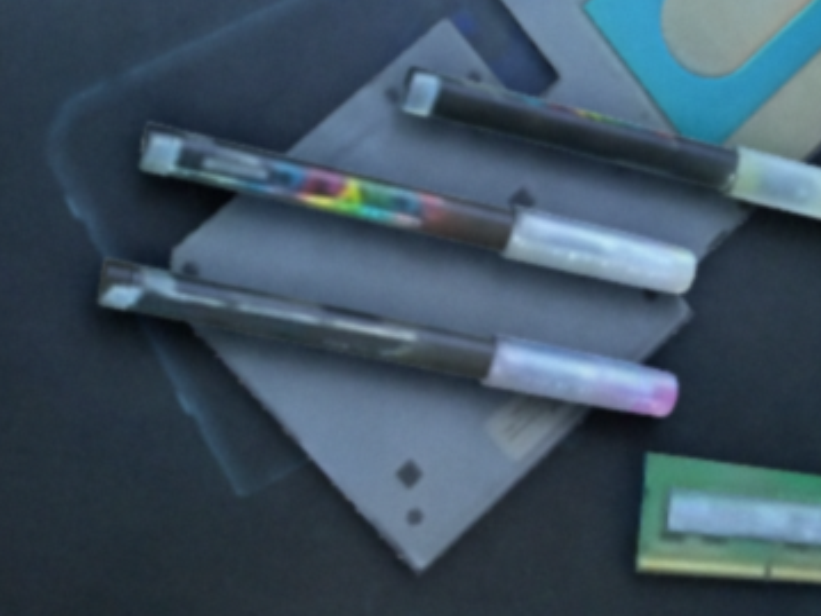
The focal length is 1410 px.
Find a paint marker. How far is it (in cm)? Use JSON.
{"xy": [593, 140], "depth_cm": 35.6}
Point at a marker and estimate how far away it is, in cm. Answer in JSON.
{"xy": [168, 154], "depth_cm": 32.6}
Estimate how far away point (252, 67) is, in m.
0.34
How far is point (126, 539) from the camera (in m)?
0.34
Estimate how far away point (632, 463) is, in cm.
37.4
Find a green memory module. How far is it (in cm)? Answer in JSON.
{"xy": [758, 516], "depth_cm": 38.0}
